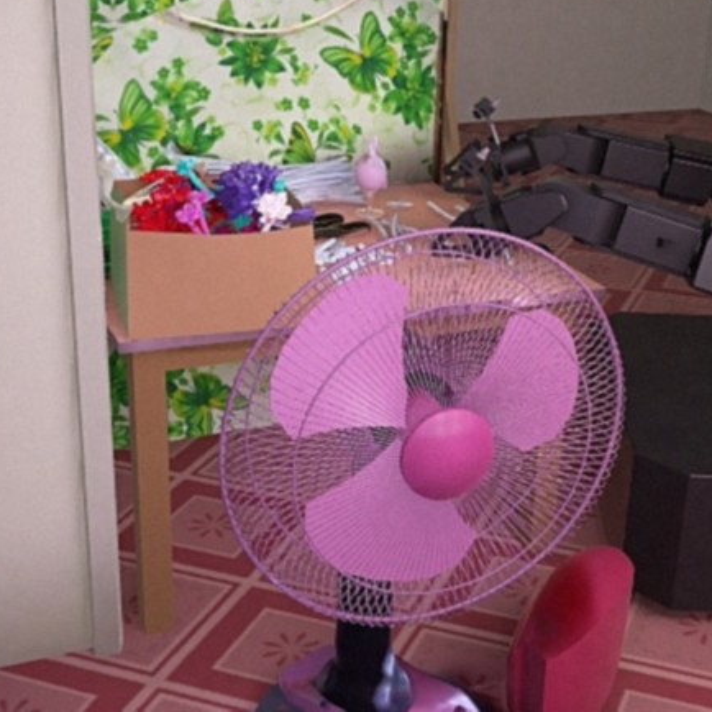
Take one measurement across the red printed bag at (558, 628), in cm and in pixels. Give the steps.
Actual size ≈ 13.3 cm
Endpoints: (518, 621), (623, 640)
Size in the image = sqrt((623 - 518)^2 + (640 - 621)^2) = 107 px
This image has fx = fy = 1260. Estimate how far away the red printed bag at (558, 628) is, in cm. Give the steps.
Distance from the camera = focal length * actual size / size in the image = 1260 * 13.3 / 107 = 156.6 cm
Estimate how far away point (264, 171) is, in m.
1.558
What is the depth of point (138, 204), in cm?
152.1
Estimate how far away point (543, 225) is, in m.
1.600
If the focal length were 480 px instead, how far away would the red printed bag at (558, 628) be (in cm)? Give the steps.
Distance from the camera = focal length * actual size / size in the image = 480 * 13.3 / 107 = 59.7 cm
